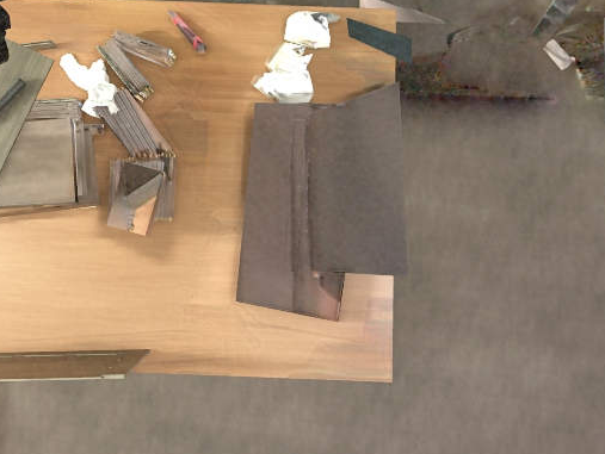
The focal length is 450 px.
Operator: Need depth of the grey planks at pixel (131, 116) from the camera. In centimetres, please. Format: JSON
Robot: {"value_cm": 142}
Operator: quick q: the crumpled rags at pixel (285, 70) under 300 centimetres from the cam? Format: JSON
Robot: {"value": true}
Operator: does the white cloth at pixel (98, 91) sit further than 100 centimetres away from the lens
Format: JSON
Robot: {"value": true}
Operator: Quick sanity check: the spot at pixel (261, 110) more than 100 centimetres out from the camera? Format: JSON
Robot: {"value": true}
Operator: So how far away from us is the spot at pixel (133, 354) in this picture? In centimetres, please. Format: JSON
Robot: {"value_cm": 143}
